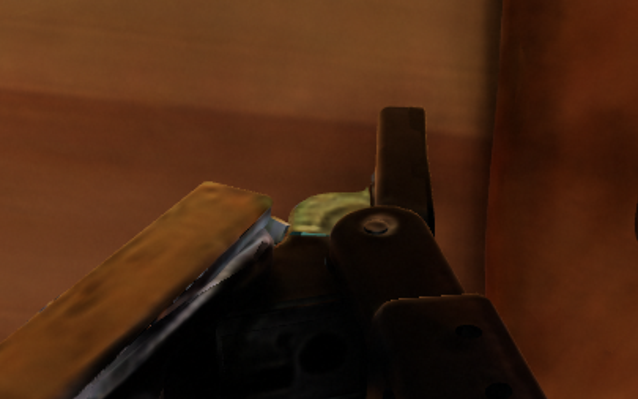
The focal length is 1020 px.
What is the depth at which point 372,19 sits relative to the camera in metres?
0.176

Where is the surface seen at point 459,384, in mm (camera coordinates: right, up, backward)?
(12, -16, -90)

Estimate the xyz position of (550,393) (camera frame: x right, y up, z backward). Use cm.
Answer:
(4.6, -3.9, -20.4)

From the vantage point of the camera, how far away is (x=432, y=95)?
0.599 feet

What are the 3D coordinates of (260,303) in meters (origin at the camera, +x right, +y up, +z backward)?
(-0.007, -0.012, -0.117)

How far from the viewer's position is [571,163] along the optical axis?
0.180 metres

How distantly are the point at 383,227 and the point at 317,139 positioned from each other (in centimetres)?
6.7

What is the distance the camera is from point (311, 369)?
12.2 cm

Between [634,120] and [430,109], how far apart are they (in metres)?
0.036

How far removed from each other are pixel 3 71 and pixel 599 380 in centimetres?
12.8

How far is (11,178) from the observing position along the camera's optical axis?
191 millimetres

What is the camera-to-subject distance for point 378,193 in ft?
0.450

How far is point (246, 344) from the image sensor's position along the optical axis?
11.7 cm

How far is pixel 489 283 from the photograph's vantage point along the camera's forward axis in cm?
19.4

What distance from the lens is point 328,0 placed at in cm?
17.4
